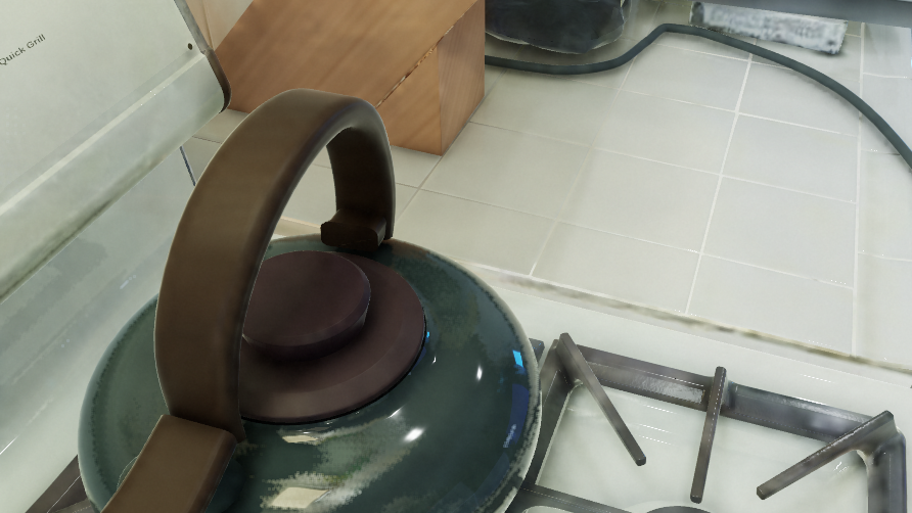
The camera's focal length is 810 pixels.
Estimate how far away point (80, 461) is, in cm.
35.7
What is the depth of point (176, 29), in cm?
48.4
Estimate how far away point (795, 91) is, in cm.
78.6
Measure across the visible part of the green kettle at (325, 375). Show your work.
Real size ≈ 17.3 cm
Endpoints: (160, 285), (521, 483)
Apparent size = √((521 - 160)² + (483 - 285)²) = 412 px
